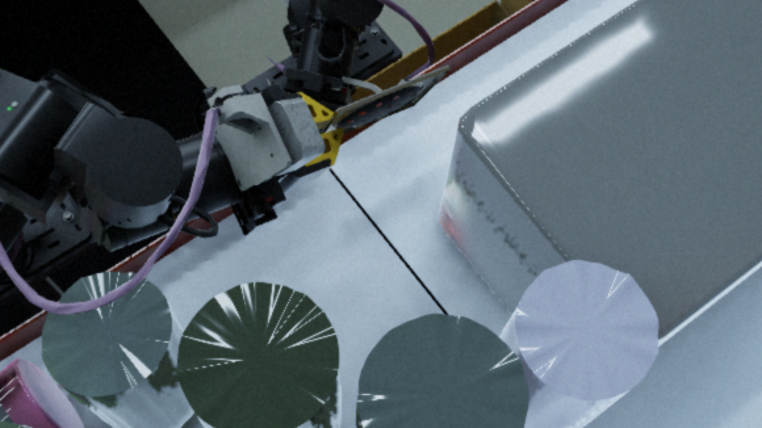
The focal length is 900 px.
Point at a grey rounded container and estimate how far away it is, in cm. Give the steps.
Location: (719, 187)
Opposite edges: (564, 46), (746, 278)
Size in pixels = sqrt((746 - 564)^2 + (278 - 46)^2) = 295 px
True size ≈ 21.6 cm
Distance = focal length * true size / size in pixels = 900 * 21.6 / 295 = 65.9 cm
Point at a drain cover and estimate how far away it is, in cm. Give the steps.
Location: (368, 107)
Opposite edges: (322, 129), (438, 81)
Size in pixels = sqrt((438 - 322)^2 + (129 - 81)^2) = 126 px
True size ≈ 10.4 cm
Distance = focal length * true size / size in pixels = 900 * 10.4 / 126 = 74.3 cm
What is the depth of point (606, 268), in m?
0.56
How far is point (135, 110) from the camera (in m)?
2.30
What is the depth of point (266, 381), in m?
0.52
